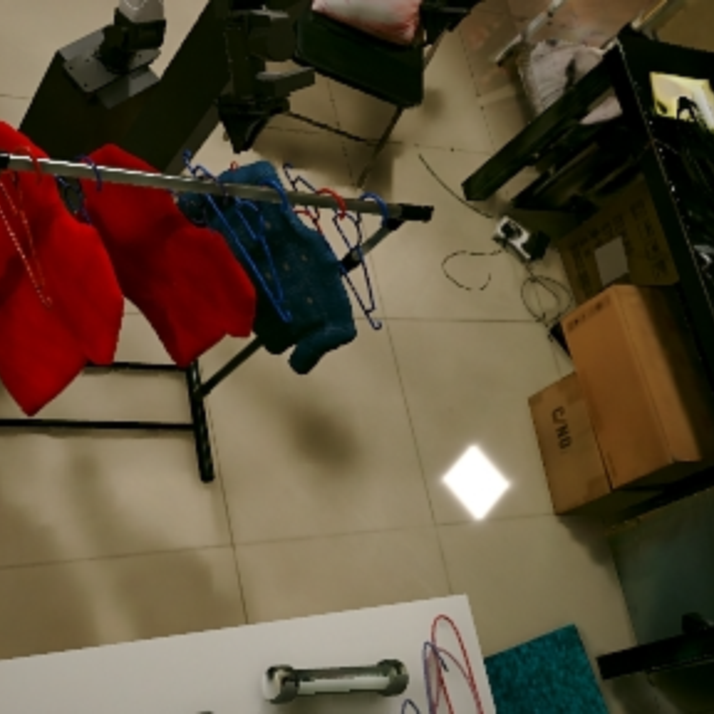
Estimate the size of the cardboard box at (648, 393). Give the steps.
Real span ≈ 54.7 cm
Endpoints: (612, 285), (677, 480)
Span in the image = √((677 − 612)² + (480 − 285)²) = 206 px
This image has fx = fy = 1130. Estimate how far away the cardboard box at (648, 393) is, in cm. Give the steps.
Distance = focal length × real span / span in the image = 1130 × 54.7 / 206 = 300.1 cm
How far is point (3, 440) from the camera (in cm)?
248.7
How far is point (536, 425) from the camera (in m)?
3.260
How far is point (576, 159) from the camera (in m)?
3.339
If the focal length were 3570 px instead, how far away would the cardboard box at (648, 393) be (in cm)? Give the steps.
Distance = focal length × real span / span in the image = 3570 × 54.7 / 206 = 948.0 cm
